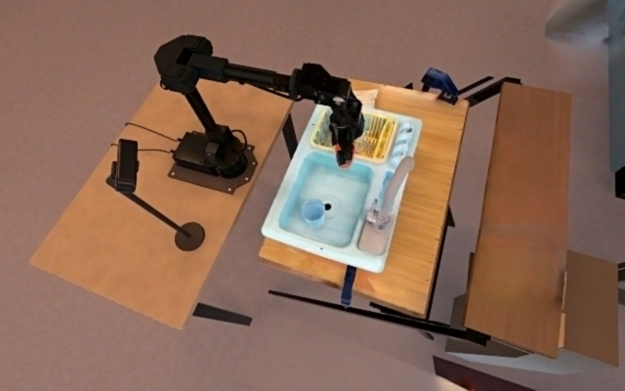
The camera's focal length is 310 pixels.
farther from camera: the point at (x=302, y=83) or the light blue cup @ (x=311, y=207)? The light blue cup @ (x=311, y=207)
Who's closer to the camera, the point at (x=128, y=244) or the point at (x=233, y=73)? The point at (x=233, y=73)
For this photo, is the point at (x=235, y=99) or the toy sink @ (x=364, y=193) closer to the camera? The toy sink @ (x=364, y=193)
